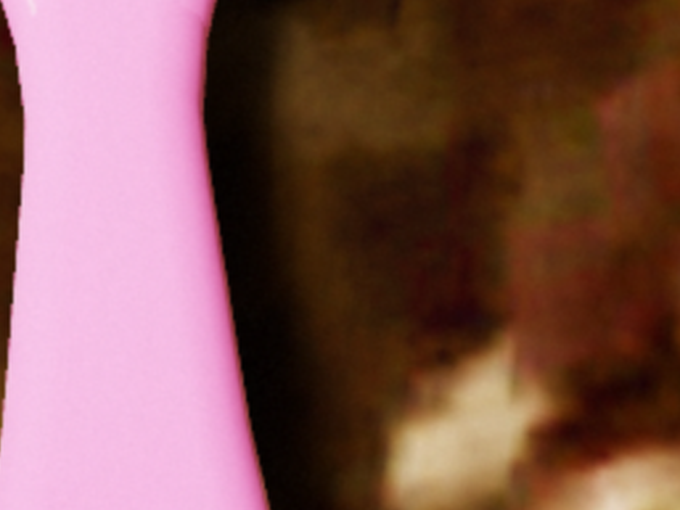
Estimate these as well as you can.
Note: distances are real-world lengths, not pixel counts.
direct distance the point at (152, 109)–the point at (226, 421):
2.3 cm
camera-to-point at (226, 421) distance:
11.5 cm
the point at (194, 432) to the point at (25, 297) straight line:
1.5 cm
